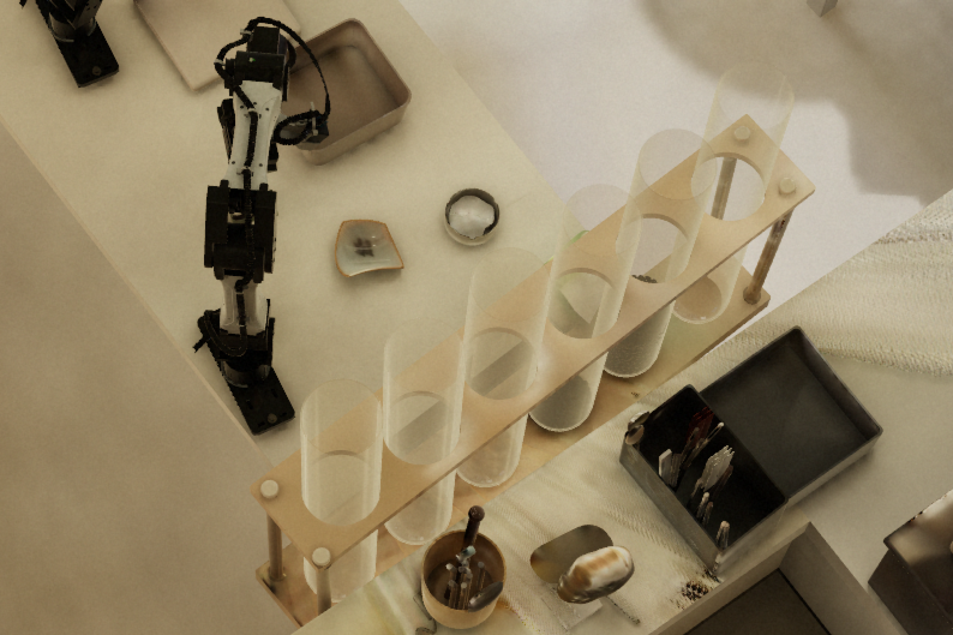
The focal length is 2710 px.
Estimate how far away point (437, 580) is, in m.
3.60
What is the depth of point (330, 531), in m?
3.46
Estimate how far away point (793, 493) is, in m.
3.62
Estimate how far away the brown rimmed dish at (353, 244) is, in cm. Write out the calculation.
True size ~ 8.8 cm
Edge pixels: (335, 250), (393, 241)
Size in the image = sqrt((393 - 335)**2 + (250 - 241)**2) = 59 px
Distance = focal length * true size / size in the image = 2710 * 8.8 / 59 = 404.2 cm
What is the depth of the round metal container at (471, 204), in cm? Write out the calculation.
True size ~ 8.8 cm
Edge pixels: (471, 188), (471, 244)
Size in the image = 244 - 188 = 56 px
Distance = focal length * true size / size in the image = 2710 * 8.8 / 56 = 425.9 cm
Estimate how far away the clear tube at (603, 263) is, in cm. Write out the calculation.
True size ~ 10.1 cm
Edge pixels: (554, 251), (631, 270)
Size in the image = sqrt((631 - 554)**2 + (270 - 251)**2) = 79 px
Distance = focal length * true size / size in the image = 2710 * 10.1 / 79 = 346.5 cm
